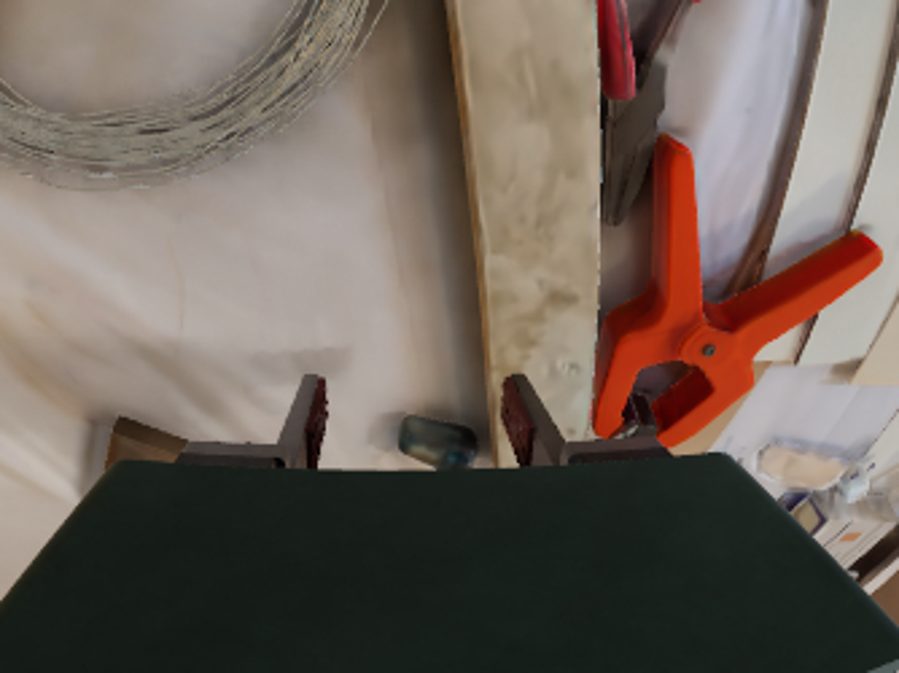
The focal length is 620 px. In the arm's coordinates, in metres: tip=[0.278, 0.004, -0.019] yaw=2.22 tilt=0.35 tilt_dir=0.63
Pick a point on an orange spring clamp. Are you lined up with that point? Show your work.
Orange spring clamp: pixel (819, 281)
Going straight down, the gripper lands at: (411, 301)
Gap right in the image ≈ 0.174 m
Gap up in the image ≈ 0.030 m
Image right, in the arm's axes = (cos(yaw), sin(yaw)) = (cos(2.22), sin(2.22)) = (-0.605, 0.797)
Image up, in the arm's axes = (-sin(yaw), cos(yaw)) = (-0.797, -0.605)
Move = gap right × image right + gap up × image up = 0.174 × (-0.605, 0.797) + 0.030 × (-0.797, -0.605) = (-0.129, 0.121) m
New position = tip + move = (0.278, 0.004) + (-0.129, 0.121) = (0.149, 0.125) m
Length of the move = √((-0.129)² + 0.121²) = 0.177 m
Lined up (within 0.02 m)? 0.177 ≥ 0.02, so no
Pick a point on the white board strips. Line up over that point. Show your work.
White board strips: pixel (849, 324)
Going straight down, the gripper lands at: (411, 301)
Gap right in the image ≈ 0.223 m
Gap up in the image ≈ -0.007 m
Image right, in the arm's axes = (cos(yaw), sin(yaw)) = (cos(2.22), sin(2.22)) = (-0.605, 0.797)
Image up, in the arm's axes = (-sin(yaw), cos(yaw)) = (-0.797, -0.605)
Move = gap right × image right + gap up × image up = 0.223 × (-0.605, 0.797) + (-0.007) × (-0.797, -0.605) = (-0.129, 0.182) m
New position = tip + move = (0.278, 0.004) + (-0.129, 0.182) = (0.149, 0.186) m
Length of the move = √((-0.129)² + 0.182²) = 0.223 m
Already lined up (within 0.02 m)? 0.223 ≥ 0.02, so no
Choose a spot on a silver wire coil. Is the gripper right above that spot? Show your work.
Silver wire coil: pixel (109, 149)
Going straight down, the gripper lands at: (411, 301)
Gap right in the image ≈ -0.109 m
Gap up in the image ≈ 0.079 m
Image right, in the arm's axes = (cos(yaw), sin(yaw)) = (cos(2.22), sin(2.22)) = (-0.605, 0.797)
Image up, in the arm's axes = (-sin(yaw), cos(yaw)) = (-0.797, -0.605)
Move = gap right × image right + gap up × image up = -0.109 × (-0.605, 0.797) + 0.079 × (-0.797, -0.605) = (0.003, -0.135) m
New position = tip + move = (0.278, 0.004) + (0.003, -0.135) = (0.281, -0.131) m
Length of the move = √(0.003² + (-0.135)²) = 0.135 m
Lined up (within 0.02 m)? 0.135 ≥ 0.02, so no
